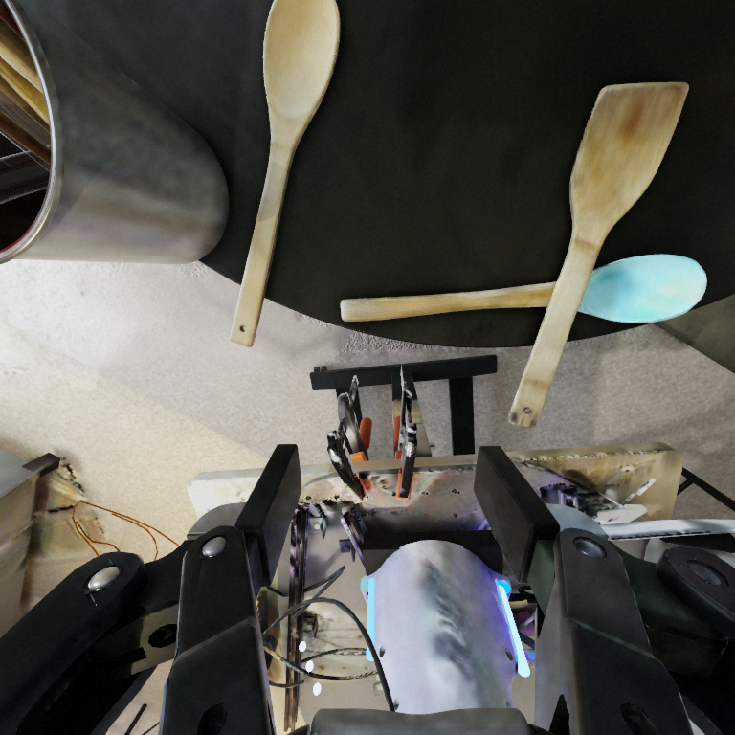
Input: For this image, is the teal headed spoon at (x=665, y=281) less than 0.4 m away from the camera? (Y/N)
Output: Y
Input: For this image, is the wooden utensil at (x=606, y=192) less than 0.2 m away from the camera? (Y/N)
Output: N
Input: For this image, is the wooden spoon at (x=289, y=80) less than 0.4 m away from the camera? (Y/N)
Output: Y
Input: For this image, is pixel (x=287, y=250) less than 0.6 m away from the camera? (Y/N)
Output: Y
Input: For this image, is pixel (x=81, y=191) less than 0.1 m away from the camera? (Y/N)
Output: N
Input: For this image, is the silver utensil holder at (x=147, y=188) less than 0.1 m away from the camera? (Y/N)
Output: N
